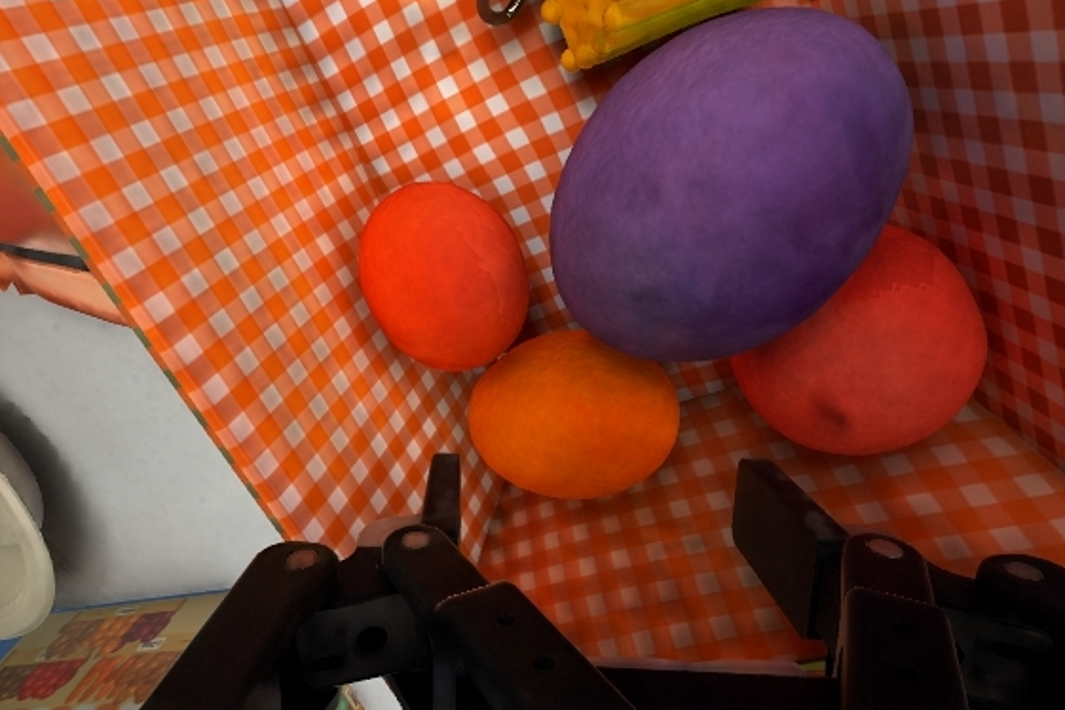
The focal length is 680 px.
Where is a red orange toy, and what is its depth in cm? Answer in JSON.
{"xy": [466, 306], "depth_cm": 17.0}
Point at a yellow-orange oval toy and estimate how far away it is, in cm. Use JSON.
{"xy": [625, 409], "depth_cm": 17.5}
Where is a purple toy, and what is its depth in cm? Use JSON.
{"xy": [716, 217], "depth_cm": 12.6}
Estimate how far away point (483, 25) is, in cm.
18.4
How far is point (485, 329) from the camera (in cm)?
17.4
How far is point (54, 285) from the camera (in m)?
0.26
